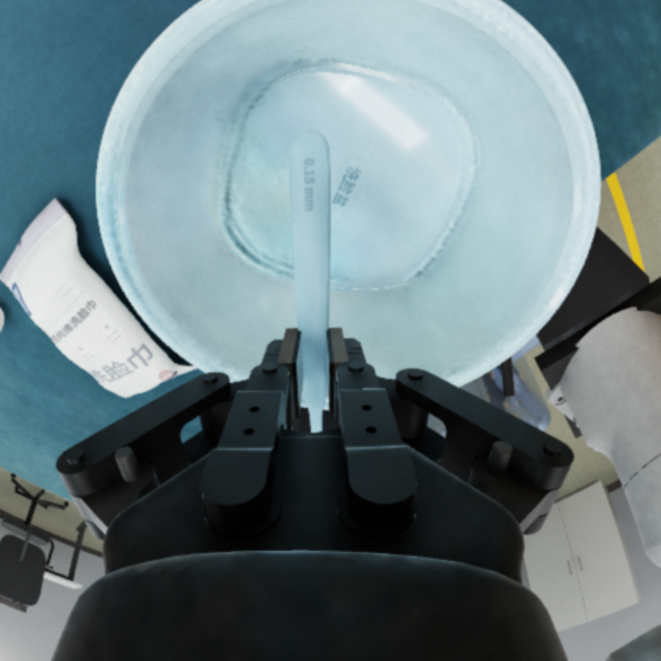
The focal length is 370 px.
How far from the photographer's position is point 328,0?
109mm

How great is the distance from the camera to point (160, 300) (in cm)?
19.9

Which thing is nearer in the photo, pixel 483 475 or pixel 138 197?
pixel 483 475

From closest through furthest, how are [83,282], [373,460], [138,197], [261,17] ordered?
1. [373,460]
2. [261,17]
3. [138,197]
4. [83,282]

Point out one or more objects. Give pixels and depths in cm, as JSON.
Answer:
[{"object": "white pack", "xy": [74, 306], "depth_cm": 24.5}, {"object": "light blue toothbrush", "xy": [304, 186], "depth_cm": 13.0}]

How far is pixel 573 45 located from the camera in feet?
0.52

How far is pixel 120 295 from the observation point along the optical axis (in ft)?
0.94

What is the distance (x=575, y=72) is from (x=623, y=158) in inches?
3.19

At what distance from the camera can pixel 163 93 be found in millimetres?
128

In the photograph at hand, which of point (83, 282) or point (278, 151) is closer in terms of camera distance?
point (278, 151)

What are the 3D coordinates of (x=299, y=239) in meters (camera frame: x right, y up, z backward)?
(-0.011, 0.034, -0.137)

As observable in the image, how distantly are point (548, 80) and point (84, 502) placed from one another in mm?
217

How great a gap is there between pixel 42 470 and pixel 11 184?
574 mm

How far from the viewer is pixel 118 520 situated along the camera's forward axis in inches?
2.30

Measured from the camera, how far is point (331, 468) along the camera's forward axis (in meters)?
0.07

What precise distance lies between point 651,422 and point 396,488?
0.32m

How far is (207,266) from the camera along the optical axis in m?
0.24

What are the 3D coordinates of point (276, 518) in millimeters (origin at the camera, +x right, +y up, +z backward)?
(-10, -34, -61)
